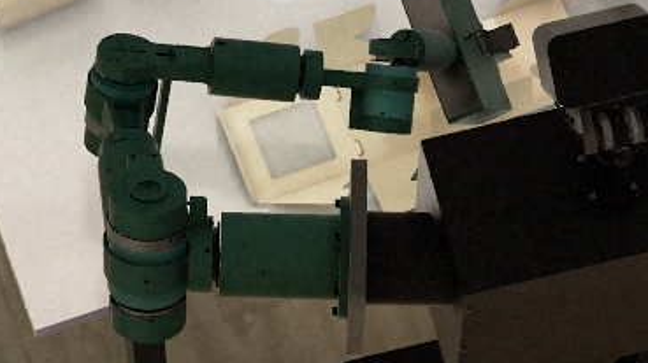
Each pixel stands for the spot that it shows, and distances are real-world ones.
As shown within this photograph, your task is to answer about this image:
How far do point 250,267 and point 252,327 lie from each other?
1.472m

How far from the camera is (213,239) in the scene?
12.566ft

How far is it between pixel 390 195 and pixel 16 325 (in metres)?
0.970

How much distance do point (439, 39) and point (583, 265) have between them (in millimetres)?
553

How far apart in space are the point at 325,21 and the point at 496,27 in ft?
0.641

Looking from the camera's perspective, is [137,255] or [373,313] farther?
[373,313]

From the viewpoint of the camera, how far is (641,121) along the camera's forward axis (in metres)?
3.666

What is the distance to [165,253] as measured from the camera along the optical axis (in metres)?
3.807

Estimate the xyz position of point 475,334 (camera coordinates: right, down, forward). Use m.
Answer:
(0.143, 0.145, 3.843)

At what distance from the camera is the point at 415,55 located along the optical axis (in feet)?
13.651

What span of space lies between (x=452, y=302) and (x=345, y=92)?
0.713 metres

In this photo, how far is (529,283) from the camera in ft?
12.310

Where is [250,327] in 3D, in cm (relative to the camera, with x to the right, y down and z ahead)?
(-9.6, 19.0, 528.1)

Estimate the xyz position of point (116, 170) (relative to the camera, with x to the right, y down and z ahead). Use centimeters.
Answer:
(-20.5, -1.0, 401.0)

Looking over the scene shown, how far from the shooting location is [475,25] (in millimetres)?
4352

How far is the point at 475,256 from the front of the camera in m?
3.754

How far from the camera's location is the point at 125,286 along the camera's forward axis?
3.828 meters

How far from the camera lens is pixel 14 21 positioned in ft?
14.858

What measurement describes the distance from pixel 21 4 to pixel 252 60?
0.461 metres
